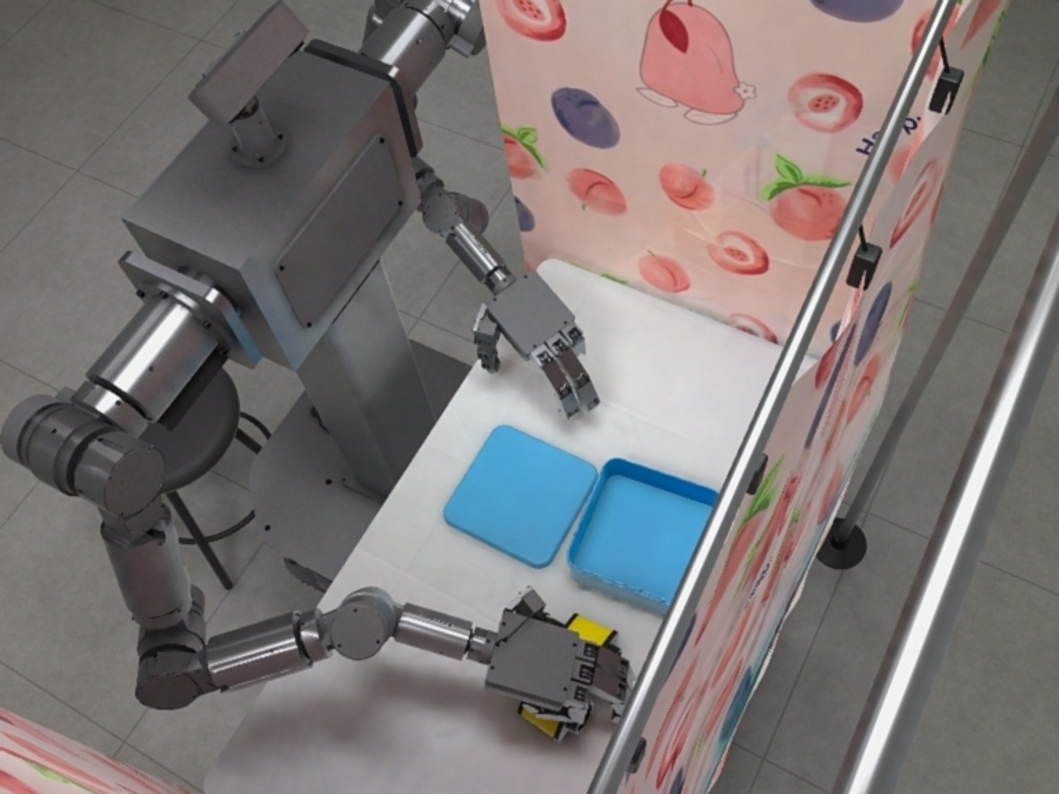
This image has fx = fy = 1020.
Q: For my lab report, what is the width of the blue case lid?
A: 0.19 metres.
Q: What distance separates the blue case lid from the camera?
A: 1.55 metres.
